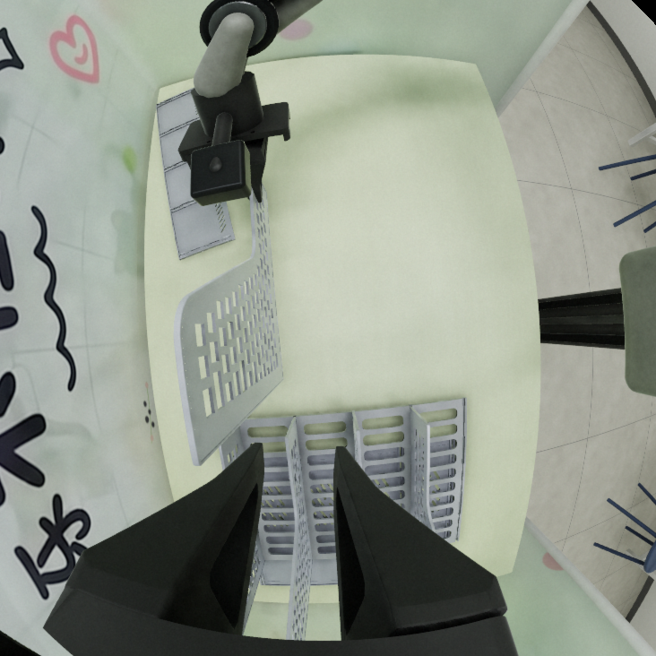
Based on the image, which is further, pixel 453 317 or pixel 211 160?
pixel 453 317

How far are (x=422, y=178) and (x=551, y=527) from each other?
1.750m

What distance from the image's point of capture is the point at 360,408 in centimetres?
43.1

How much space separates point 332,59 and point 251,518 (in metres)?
0.636

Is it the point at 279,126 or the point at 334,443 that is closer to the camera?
the point at 279,126

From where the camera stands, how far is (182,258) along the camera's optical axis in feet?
1.410

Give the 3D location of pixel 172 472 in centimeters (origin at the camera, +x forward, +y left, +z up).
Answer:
(43.3, 24.4, -22.8)

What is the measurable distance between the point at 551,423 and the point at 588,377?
293 mm

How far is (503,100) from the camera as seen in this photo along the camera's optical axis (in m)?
0.532

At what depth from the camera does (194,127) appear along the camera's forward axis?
0.852 feet

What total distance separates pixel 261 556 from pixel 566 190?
5.845ft

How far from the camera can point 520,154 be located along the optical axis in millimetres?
1166

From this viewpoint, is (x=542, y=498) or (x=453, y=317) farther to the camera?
(x=542, y=498)

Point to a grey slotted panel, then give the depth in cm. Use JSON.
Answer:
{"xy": [456, 525], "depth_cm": 41.5}

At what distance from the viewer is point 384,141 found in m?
0.432

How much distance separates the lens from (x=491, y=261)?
430 millimetres

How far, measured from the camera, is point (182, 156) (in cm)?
24.4

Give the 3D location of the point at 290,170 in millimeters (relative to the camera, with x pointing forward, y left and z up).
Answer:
(433, 52, 230)
